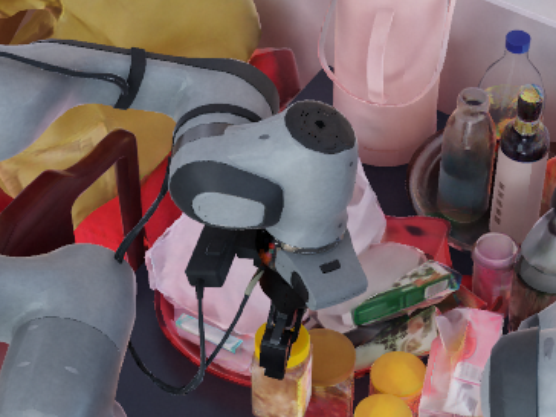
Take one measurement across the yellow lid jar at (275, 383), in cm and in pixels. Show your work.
Real span ≈ 6.7 cm
Opposite edges: (252, 383), (311, 383)
Span in pixels = 311 - 252 = 59 px
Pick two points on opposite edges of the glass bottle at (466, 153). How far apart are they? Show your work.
Real span ≈ 6.7 cm
Opposite edges: (441, 151), (493, 157)
Span in pixels = sqrt((493 - 441)^2 + (157 - 151)^2) = 52 px
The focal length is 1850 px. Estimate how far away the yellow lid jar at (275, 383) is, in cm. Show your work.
Depth = focal length * real span / span in pixels = 1850 * 6.7 / 59 = 210.1 cm
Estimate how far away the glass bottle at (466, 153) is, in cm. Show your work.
Depth = focal length * real span / span in pixels = 1850 * 6.7 / 52 = 238.4 cm
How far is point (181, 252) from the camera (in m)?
2.275
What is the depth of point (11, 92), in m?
1.692
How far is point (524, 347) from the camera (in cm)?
140.0
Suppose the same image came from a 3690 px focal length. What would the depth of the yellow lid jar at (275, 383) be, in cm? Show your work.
Depth = focal length * real span / span in pixels = 3690 * 6.7 / 59 = 419.0 cm
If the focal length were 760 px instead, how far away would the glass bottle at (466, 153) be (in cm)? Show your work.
Depth = focal length * real span / span in pixels = 760 * 6.7 / 52 = 97.9 cm
